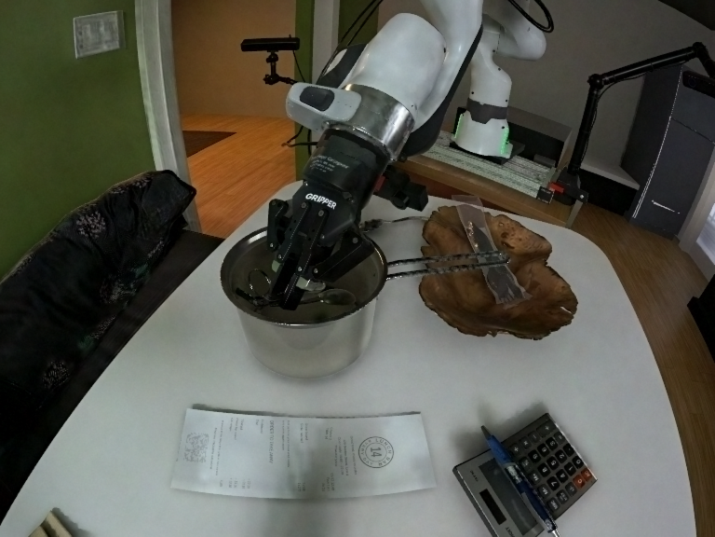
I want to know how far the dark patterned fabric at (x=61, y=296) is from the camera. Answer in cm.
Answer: I'd estimate 51.6 centimeters.
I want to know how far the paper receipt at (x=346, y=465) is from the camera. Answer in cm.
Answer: I'd estimate 26.6 centimeters.
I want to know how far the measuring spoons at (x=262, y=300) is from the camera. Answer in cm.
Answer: I'd estimate 30.8 centimeters.
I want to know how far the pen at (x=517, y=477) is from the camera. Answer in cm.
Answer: I'd estimate 22.9 centimeters.
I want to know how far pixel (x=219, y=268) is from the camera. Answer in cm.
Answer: I'd estimate 48.2 centimeters.
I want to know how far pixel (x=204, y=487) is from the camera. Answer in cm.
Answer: I'd estimate 23.1 centimeters.
